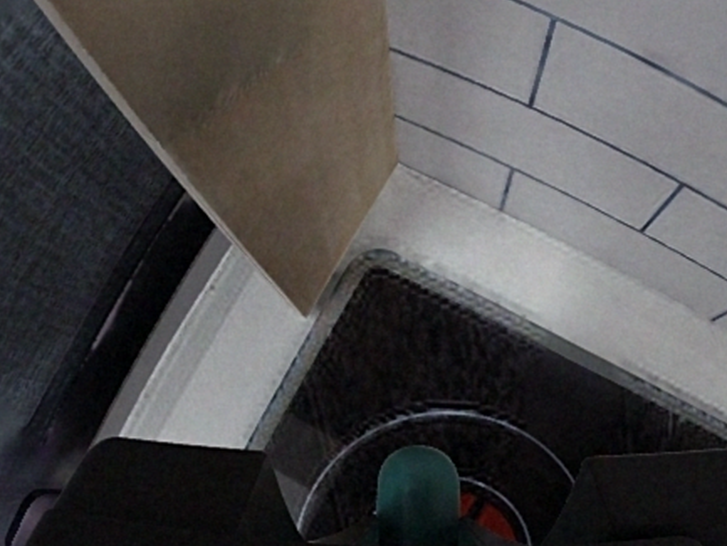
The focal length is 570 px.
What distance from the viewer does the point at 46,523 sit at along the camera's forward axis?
4.1 centimetres

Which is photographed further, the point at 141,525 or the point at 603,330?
the point at 603,330

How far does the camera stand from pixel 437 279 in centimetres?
21.0

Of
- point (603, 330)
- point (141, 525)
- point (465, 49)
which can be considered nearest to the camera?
point (141, 525)

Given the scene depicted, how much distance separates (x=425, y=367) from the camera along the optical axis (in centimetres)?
20.1

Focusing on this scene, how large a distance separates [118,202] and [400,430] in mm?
181

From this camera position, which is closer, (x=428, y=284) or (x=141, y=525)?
(x=141, y=525)

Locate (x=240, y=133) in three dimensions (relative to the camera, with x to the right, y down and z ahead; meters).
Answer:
(-0.026, -0.029, 0.117)

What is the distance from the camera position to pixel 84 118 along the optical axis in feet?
0.73

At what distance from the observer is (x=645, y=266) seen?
0.19 m

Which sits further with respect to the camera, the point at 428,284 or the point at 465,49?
the point at 428,284

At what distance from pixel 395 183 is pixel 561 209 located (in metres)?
0.07

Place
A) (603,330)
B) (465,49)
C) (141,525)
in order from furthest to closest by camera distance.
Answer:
(603,330) > (465,49) > (141,525)

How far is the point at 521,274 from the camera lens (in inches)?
8.35

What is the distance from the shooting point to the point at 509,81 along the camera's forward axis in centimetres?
14.7

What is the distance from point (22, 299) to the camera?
0.23m

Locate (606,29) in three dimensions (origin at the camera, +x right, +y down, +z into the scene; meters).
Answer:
(0.053, -0.055, 0.111)

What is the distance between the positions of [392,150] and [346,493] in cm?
12.8

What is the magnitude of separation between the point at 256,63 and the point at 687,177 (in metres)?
0.12

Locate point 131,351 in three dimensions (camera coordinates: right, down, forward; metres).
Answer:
(-0.148, 0.049, 0.339)

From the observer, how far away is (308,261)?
189 mm

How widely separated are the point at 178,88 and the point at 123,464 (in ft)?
0.22

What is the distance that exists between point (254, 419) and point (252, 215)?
0.10 m
